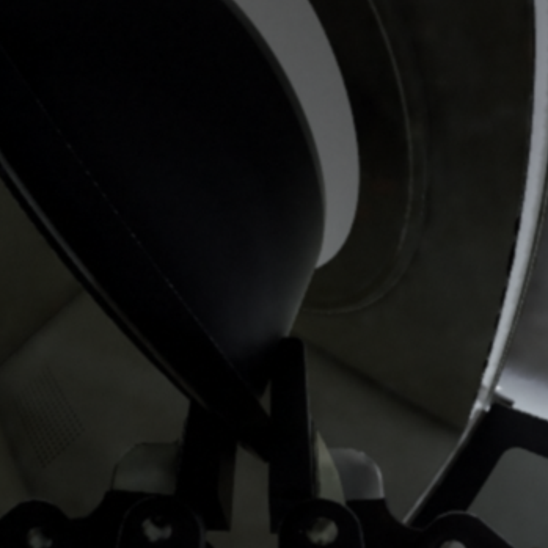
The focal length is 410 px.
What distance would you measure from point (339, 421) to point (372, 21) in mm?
204

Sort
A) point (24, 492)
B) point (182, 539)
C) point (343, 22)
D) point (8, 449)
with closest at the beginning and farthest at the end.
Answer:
1. point (182, 539)
2. point (343, 22)
3. point (24, 492)
4. point (8, 449)

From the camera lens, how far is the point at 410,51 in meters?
0.080

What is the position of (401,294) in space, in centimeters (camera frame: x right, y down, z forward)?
(4.9, 0.8, 15.3)

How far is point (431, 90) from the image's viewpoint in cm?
8.4

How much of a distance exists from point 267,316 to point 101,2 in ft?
0.193

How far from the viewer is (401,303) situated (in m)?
0.157

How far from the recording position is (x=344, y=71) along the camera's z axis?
102 millimetres

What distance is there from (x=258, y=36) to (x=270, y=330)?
0.184ft

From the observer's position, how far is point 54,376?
30.7cm

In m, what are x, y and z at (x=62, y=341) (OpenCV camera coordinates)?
(-0.189, 0.063, 0.332)

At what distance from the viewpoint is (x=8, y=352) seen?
1.106ft

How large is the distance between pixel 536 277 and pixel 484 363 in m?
0.054

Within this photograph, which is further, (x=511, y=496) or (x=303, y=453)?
(x=511, y=496)

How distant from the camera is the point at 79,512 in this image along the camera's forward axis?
8.61 inches

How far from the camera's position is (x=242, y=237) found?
0.062m

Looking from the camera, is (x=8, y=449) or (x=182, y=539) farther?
(x=8, y=449)
